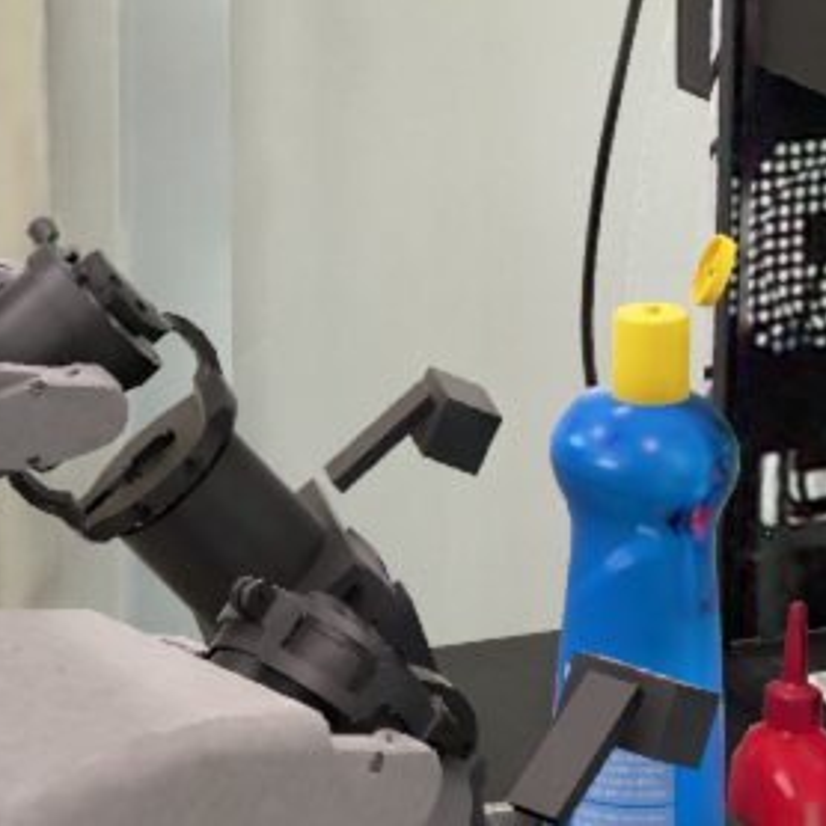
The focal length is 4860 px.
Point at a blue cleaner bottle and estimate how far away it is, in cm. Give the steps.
Pixel: (637, 568)
Opposite edges: (568, 511), (721, 509)
Apparent size = sqrt((721 - 568)^2 + (511 - 509)^2) = 153 px
True size ≈ 5.3 cm
Depth = focal length * true size / apparent size = 4860 * 5.3 / 153 = 168.4 cm
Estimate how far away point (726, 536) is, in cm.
199.7
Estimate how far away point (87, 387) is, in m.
1.706
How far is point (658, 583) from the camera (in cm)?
167.8
